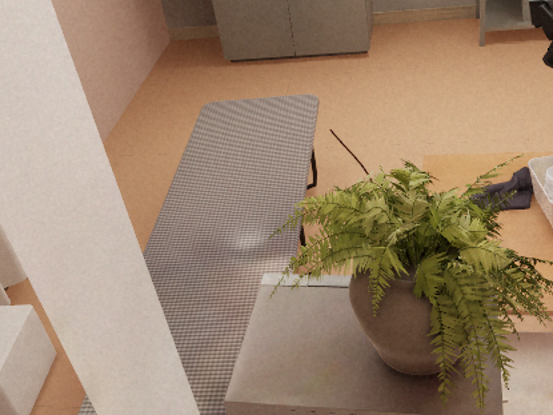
> How far does the camera sit from the fern near (x=441, y=294)? [m] Leave out the unit.
1.03
> How far does the camera sit from the spot at (x=477, y=352)? [m] Leave out the unit.
1.00
> How far does the camera sit from the spot at (x=148, y=403)? [m] Leave out the unit.
1.32
> How far does the camera sit from the spot at (x=227, y=254)? [m] Leave out the unit.
2.36
> How far does the camera sit from the spot at (x=247, y=256)? [m] Leave out the unit.
2.33
> How far does the camera sit from the spot at (x=164, y=204)? [m] Leave out the unit.
2.65
